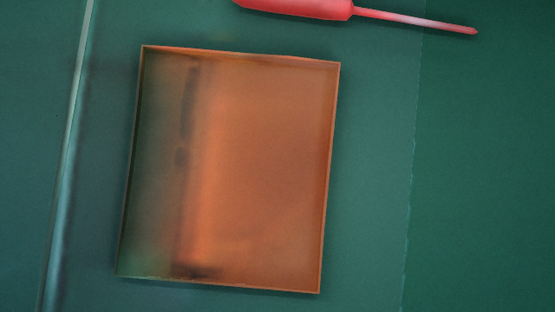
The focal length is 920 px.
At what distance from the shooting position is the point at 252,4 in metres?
0.69

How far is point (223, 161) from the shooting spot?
2.276 ft

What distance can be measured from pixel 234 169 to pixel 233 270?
3.00 inches

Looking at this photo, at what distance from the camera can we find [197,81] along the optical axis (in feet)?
2.29

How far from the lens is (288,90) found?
70.0 cm

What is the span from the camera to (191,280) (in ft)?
2.18

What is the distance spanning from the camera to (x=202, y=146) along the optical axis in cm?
69.5

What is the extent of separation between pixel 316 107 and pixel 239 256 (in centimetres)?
12.7

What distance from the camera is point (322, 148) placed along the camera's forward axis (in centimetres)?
69.6

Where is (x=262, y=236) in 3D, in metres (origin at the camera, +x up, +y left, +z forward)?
(-0.060, 0.011, 0.688)

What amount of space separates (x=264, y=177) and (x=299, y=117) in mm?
53

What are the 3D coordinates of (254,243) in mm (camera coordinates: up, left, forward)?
(-65, 17, 687)

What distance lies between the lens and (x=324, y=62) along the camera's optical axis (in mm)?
683

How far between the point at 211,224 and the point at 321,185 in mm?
88
